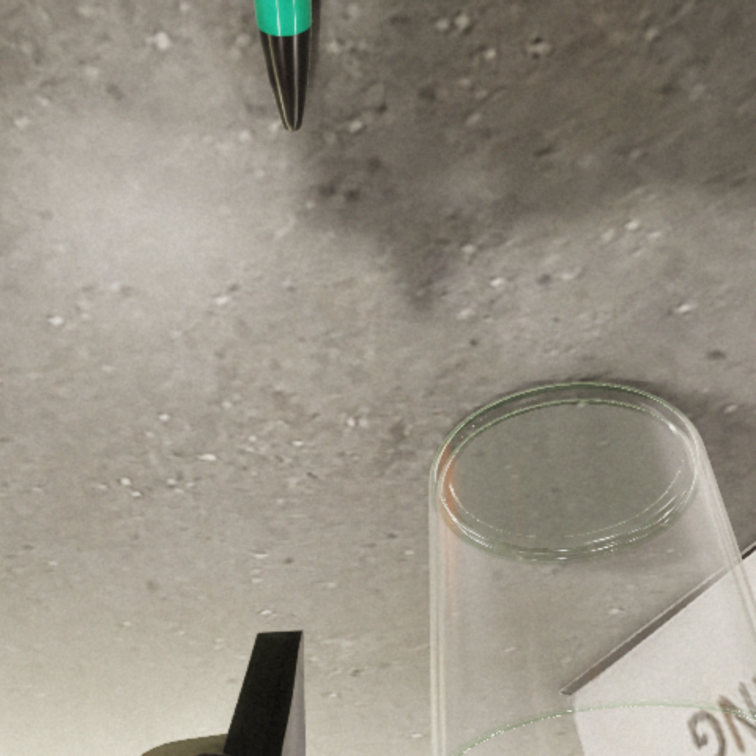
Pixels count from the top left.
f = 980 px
Q: Tell me which way, left or right, the TCP should go for the green pen. Tell me briefly.
A: The green pen? left.
Q: Distance and direction, both horizontal and vertical, from the gripper's aim to the point at [0, 339]? Tell me briefly.
A: 12.3 centimeters left and 4.1 centimeters up should do it.
Q: Compute the left/right, up/down and forward/back components of the move to the point at [306, 408], in the hand frame. Tell me briefly.
A: The fingertips need to go 5.0 centimeters left, 2.0 centimeters up and 9.9 centimeters forward.
Q: in gripper frame, up/down to the green pen? Tell me briefly.
A: Jog 9.5 centimeters up.
Q: I need the approach-axis distance from the fingertips to the green pen. Tell me briefly.
A: Roughly 3.5 centimeters ahead of the tips.
